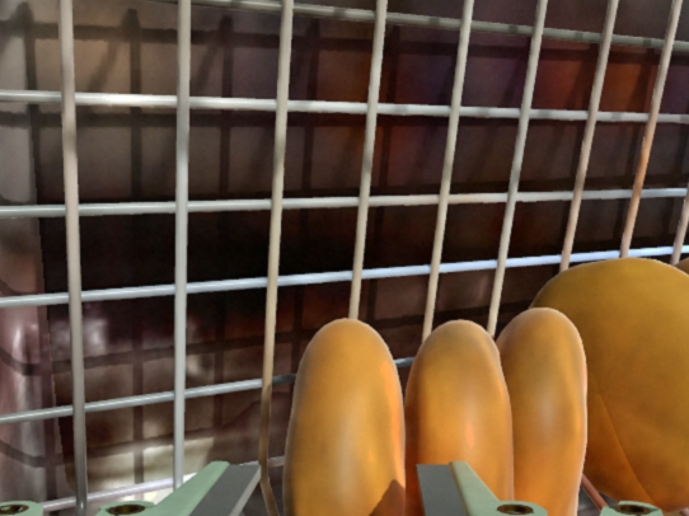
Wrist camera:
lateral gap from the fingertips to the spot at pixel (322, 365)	0.5 cm left
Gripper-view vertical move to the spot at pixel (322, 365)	up
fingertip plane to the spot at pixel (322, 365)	1.7 cm
